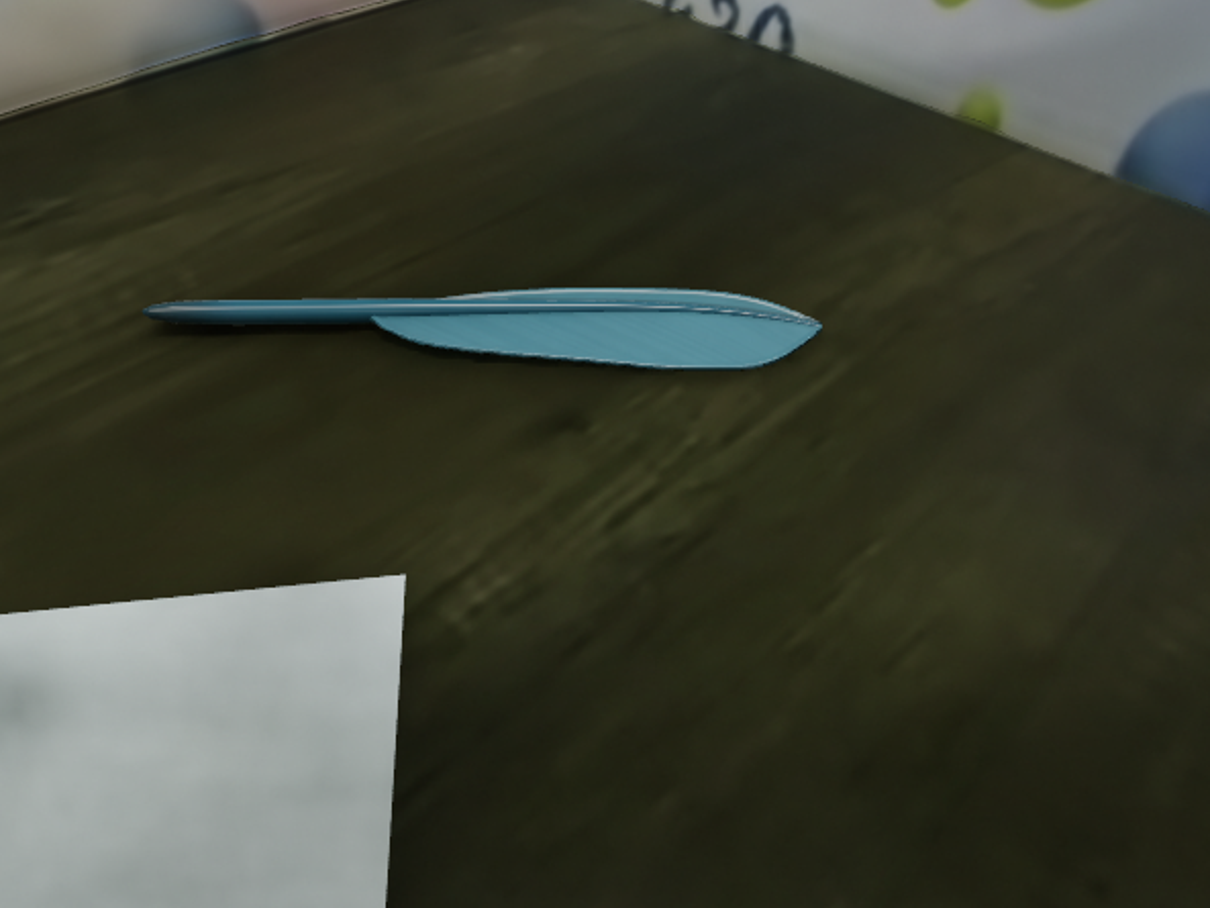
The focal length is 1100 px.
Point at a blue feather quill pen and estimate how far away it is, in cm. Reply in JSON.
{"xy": [625, 313], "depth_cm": 33.3}
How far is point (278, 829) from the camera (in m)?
0.205
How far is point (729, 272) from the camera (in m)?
0.358
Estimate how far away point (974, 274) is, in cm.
36.4
